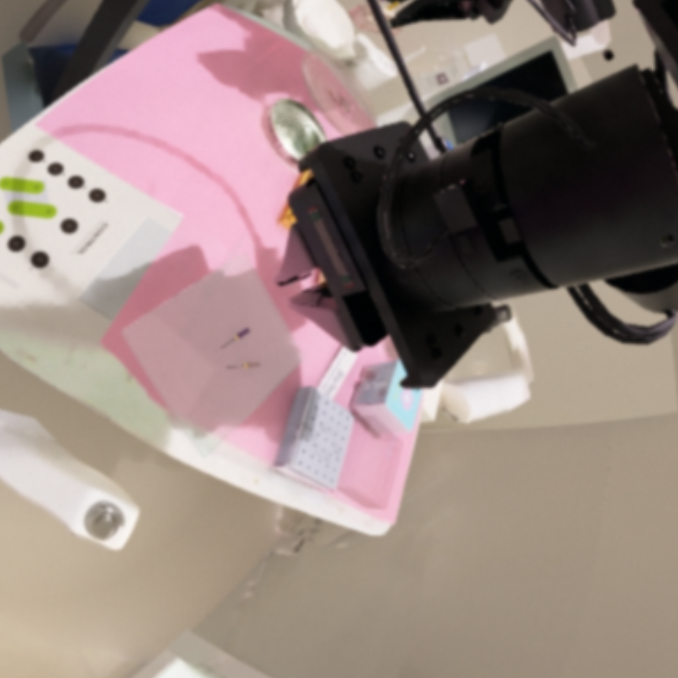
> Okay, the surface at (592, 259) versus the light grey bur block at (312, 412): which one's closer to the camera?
The surface at (592, 259).
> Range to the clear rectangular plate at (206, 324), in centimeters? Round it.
About 26 cm.
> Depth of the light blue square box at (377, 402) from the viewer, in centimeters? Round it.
About 34 cm.
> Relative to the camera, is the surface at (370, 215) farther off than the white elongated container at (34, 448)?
No.
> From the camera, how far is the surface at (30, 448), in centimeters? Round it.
About 21 cm.
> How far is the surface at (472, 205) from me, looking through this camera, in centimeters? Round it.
About 12 cm.
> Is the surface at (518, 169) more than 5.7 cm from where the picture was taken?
Yes.
